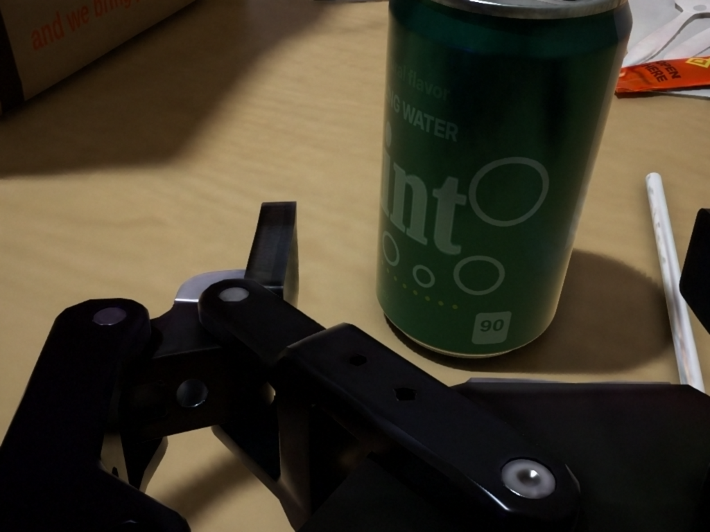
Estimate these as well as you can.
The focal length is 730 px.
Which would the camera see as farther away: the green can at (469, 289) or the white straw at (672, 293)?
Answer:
The white straw
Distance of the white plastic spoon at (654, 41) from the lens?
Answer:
15.4 inches
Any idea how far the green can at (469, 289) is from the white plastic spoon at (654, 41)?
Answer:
10.6 inches
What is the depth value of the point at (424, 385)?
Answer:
3.5 inches
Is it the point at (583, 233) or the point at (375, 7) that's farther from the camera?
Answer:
The point at (375, 7)
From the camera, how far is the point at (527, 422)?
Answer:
3.7 inches
